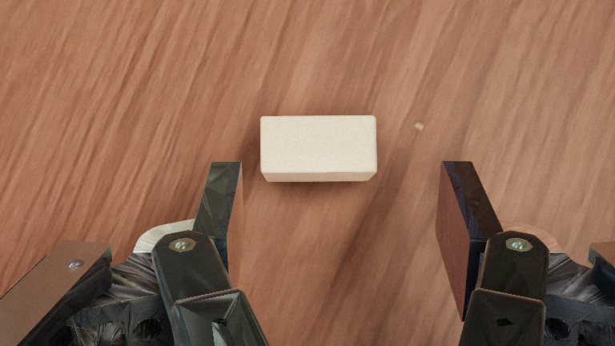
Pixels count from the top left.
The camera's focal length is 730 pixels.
[request] What depth would a depth sensor at the camera report for the block located at column 315, row 146?
[reply] Approximately 184 mm.
[request] the surface at column 463, row 205 further than 400 mm from cam
(Y/N)
[reply] N.
[request] Compute the depth of the surface at column 564, row 38 in camera coordinates.
[reply] Approximately 218 mm.
[request] Checking: how far is the surface at column 183, row 45 from my camera right now?
[reply] Approximately 217 mm.
[request] How far are the surface at column 129, row 98 and the block located at column 315, row 146 from each other?
[reply] Approximately 65 mm.
[request] How far is the surface at column 58, row 47 from me, looking through this camera?
[reply] Approximately 217 mm.
